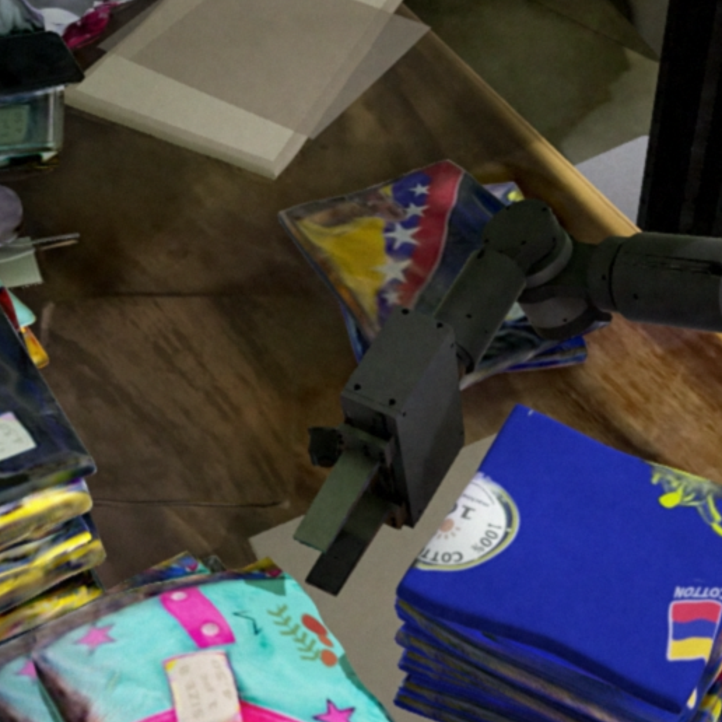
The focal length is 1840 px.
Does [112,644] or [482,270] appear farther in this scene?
[482,270]

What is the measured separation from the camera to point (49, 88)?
66.79 inches

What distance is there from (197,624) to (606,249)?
409 millimetres

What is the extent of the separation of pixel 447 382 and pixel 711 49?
746mm

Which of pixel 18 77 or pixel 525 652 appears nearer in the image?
pixel 525 652

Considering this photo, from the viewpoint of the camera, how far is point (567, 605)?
3.730ft

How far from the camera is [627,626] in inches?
44.29

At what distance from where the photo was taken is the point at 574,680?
1118 millimetres

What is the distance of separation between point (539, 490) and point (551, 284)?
224 mm

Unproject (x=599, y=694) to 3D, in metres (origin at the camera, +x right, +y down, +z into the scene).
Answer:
(0.144, 0.201, 1.111)

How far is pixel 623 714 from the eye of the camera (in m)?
1.10

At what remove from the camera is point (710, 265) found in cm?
126.7

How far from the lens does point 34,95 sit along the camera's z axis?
1.69 meters

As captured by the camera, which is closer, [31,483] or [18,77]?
[31,483]

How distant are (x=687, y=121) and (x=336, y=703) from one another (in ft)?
3.48

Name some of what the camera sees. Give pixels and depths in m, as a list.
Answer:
- folded blue fabric [574, 579]: 1.150 m
- short mauve cylinder [7, 225]: 1.582 m
- folded turquoise textile pack [189, 679]: 1.150 m

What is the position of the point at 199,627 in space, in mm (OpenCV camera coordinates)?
(-104, 172, 1182)

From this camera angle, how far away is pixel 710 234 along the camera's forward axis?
2079 millimetres
